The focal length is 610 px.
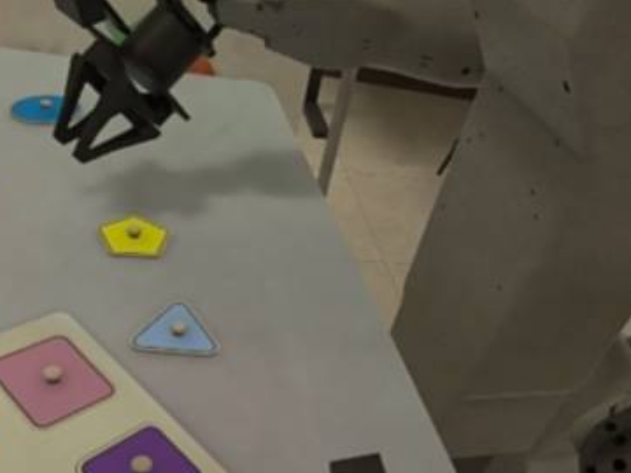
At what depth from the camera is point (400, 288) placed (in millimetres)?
1918

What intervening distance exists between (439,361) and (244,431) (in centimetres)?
27.7

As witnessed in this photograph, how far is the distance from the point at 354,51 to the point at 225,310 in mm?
313

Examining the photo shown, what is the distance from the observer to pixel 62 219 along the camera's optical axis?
1.985 feet

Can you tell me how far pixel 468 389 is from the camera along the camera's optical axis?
0.593 metres

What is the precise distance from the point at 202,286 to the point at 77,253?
0.114m

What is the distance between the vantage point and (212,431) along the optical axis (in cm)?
43.1

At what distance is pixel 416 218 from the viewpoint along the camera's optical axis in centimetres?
231.3

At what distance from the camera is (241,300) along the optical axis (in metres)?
0.560

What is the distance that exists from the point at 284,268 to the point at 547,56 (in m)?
0.301

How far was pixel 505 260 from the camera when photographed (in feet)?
1.785

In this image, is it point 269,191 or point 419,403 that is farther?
point 269,191

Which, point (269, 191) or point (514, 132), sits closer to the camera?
point (514, 132)

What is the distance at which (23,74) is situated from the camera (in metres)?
0.843

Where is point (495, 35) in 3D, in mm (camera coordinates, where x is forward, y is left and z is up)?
(533, -150, 162)

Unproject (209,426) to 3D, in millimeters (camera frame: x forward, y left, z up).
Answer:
(435, 77, -139)

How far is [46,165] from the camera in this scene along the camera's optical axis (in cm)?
67.8

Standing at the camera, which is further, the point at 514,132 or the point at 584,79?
the point at 514,132

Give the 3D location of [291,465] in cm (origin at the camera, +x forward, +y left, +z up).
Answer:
(42.0, 1.7, -16.4)

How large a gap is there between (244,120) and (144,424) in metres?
0.542

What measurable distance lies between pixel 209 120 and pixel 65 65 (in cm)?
21.2

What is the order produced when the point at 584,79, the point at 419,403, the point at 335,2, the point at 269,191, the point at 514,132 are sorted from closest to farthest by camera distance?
the point at 584,79
the point at 419,403
the point at 514,132
the point at 335,2
the point at 269,191

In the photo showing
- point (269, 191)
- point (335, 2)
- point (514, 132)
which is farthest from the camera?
point (269, 191)
